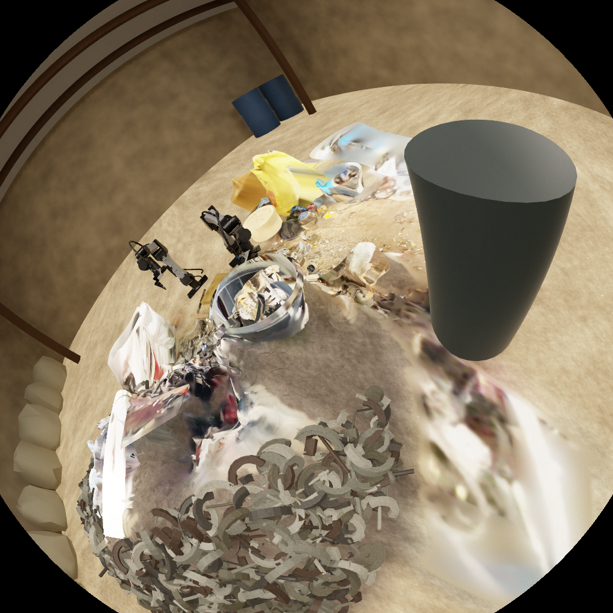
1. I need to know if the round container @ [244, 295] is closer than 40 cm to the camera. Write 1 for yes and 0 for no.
0
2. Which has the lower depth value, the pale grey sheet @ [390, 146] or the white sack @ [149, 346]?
the white sack
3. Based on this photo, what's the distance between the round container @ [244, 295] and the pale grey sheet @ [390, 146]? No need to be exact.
136 cm
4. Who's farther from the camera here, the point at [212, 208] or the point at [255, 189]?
the point at [255, 189]
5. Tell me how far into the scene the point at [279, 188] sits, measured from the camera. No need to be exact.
148 cm
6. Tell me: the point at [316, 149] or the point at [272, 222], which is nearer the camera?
the point at [272, 222]
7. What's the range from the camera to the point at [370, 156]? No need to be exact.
143 cm
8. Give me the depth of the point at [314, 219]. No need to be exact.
137 cm
